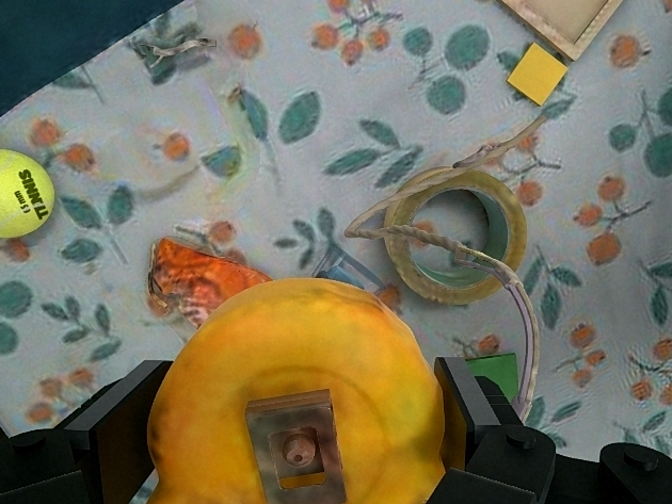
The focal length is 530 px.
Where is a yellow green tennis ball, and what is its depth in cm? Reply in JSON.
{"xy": [8, 179], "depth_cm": 37.6}
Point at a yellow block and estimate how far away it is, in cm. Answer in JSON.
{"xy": [529, 71], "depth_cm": 41.7}
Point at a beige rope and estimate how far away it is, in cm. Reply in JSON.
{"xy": [530, 324], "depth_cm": 15.5}
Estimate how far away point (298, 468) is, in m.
0.116
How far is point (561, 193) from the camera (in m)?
0.442
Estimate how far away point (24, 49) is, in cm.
41.4
